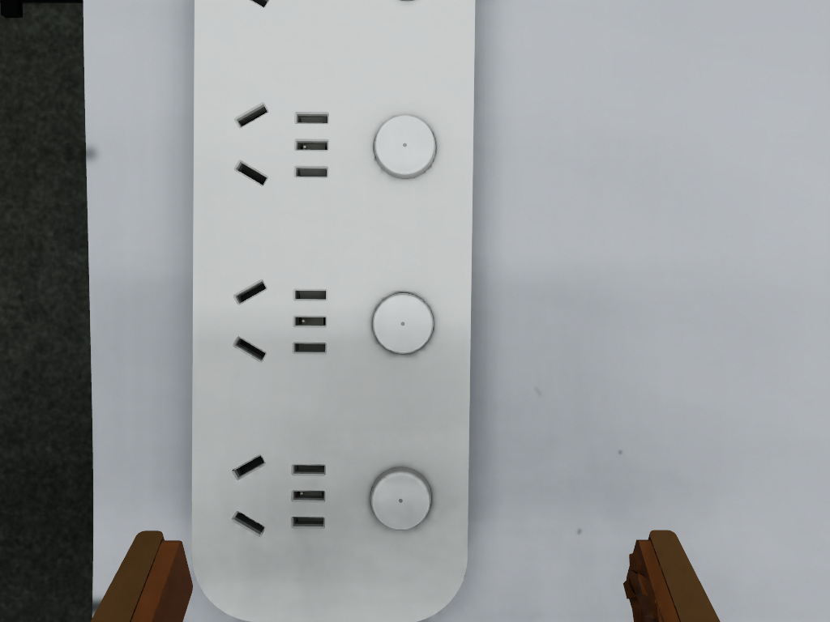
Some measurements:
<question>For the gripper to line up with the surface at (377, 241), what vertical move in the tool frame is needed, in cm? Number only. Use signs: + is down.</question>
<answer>-2.4</answer>
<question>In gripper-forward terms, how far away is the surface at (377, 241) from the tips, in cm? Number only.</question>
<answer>7.3</answer>
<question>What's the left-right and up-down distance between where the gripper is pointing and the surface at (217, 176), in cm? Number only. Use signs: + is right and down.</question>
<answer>(-4.5, -3.8)</answer>
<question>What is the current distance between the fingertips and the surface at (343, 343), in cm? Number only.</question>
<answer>6.3</answer>
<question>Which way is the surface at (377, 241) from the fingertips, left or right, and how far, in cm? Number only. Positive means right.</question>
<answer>-0.8</answer>
